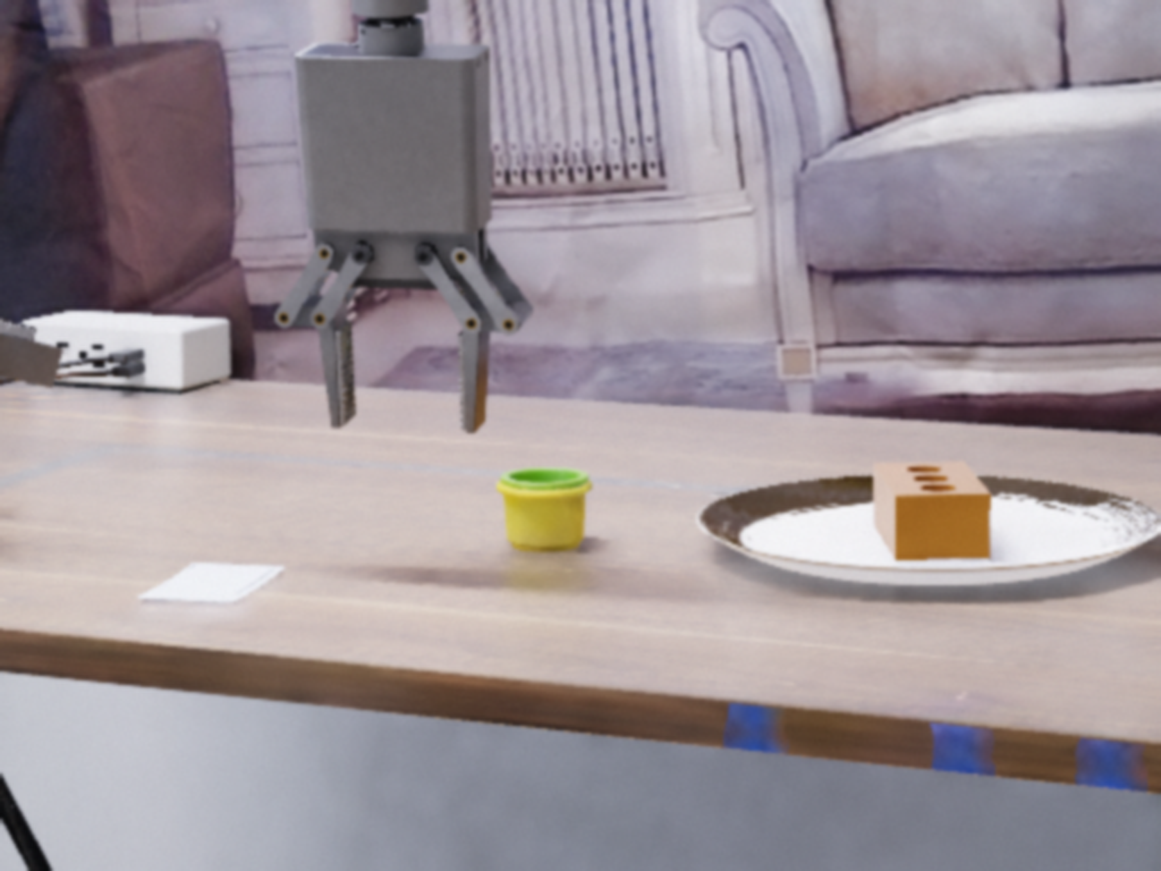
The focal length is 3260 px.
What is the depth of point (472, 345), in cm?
173.7
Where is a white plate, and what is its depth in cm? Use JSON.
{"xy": [1087, 534], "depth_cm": 185.3}
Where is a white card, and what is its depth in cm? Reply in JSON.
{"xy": [230, 584], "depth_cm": 177.4}
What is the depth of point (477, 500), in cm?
200.0
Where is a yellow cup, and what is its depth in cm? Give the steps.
Position in the image: (556, 525)
Opposite edges: (506, 517), (584, 517)
Span in pixels = 584 − 506 = 78 px
Actual span ≈ 4.4 cm
Depth = focal length × actual span / span in pixels = 3260 × 4.4 / 78 = 183.9 cm
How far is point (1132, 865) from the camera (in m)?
2.95
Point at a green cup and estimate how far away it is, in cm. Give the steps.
Position in the image: (534, 479)
Opposite edges: (501, 478), (589, 478)
Span in pixels = 589 − 501 = 88 px
Actual span ≈ 5.0 cm
Depth = focal length × actual span / span in pixels = 3260 × 5.0 / 88 = 185.2 cm
